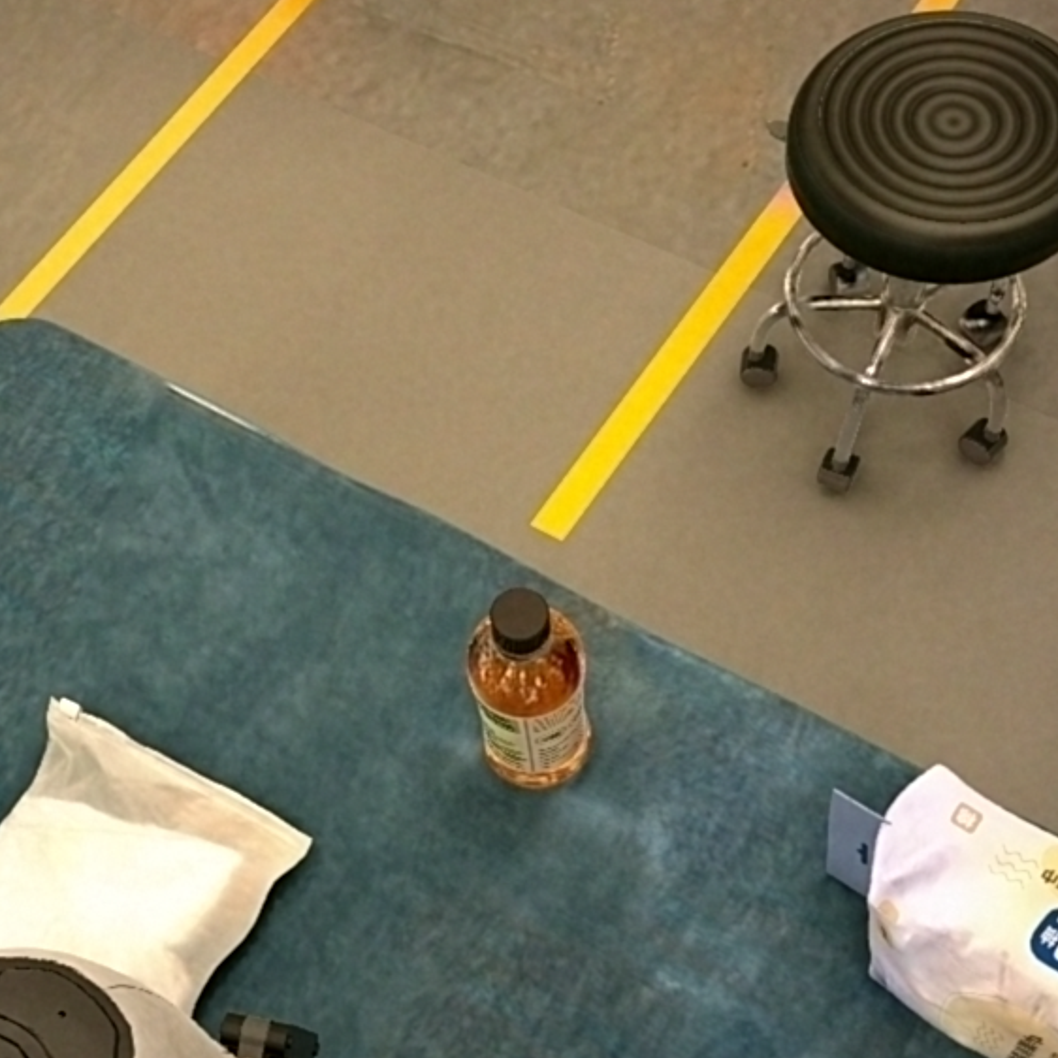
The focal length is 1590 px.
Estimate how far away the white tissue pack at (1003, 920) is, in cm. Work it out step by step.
Actual size ≈ 12.0 cm
Endpoints: (941, 1029), (1052, 836)
Size in the image = √((1052 − 941)² + (1029 − 836)²) = 223 px
Distance = focal length × actual size ÷ size in the image = 1590 × 12.0 ÷ 223 = 85.6 cm
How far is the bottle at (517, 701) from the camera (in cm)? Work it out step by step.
Actual size ≈ 5.8 cm
Endpoints: (478, 706), (583, 693)
Size in the image = √((583 − 478)² + (706 − 693)²) = 106 px
Distance = focal length × actual size ÷ size in the image = 1590 × 5.8 ÷ 106 = 87.0 cm
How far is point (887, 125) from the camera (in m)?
1.538
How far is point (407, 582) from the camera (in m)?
1.056
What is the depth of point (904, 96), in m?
1.549
